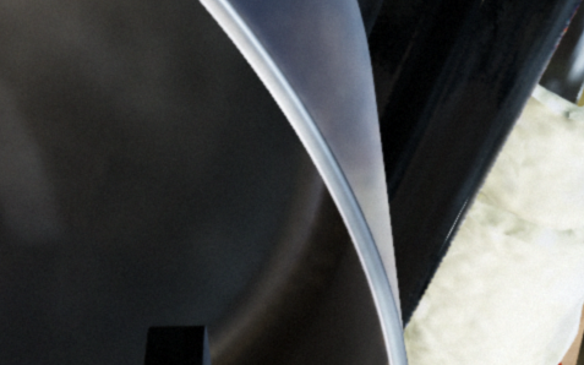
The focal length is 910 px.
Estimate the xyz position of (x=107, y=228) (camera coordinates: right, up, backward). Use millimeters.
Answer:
(-40, -10, -197)

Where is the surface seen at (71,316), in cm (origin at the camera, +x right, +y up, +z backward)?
(-5.1, -3.1, -21.1)

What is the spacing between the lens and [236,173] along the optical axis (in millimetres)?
189

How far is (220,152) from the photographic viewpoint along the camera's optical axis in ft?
0.611

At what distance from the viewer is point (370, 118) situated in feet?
0.394

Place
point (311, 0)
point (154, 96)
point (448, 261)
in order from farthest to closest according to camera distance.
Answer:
point (448, 261), point (154, 96), point (311, 0)

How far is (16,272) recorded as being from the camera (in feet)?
0.670

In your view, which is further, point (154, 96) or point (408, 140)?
point (408, 140)

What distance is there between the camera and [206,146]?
0.186 metres

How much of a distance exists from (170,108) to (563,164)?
5.64 inches

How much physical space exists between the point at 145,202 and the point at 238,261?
0.082 ft

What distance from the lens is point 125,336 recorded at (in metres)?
0.215

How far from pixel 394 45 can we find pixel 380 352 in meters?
0.084

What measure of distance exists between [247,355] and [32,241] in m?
0.055

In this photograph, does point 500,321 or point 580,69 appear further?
point 500,321

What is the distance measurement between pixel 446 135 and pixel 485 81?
15 millimetres

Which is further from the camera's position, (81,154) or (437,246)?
(437,246)

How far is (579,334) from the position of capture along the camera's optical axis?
1485mm

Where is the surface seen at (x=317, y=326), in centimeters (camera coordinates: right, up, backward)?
(0.5, -3.0, -18.9)

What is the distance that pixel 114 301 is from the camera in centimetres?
20.9

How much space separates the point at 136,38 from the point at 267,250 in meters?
0.056

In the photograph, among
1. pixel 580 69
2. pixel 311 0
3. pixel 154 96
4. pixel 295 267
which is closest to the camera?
pixel 311 0

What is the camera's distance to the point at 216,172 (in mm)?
189
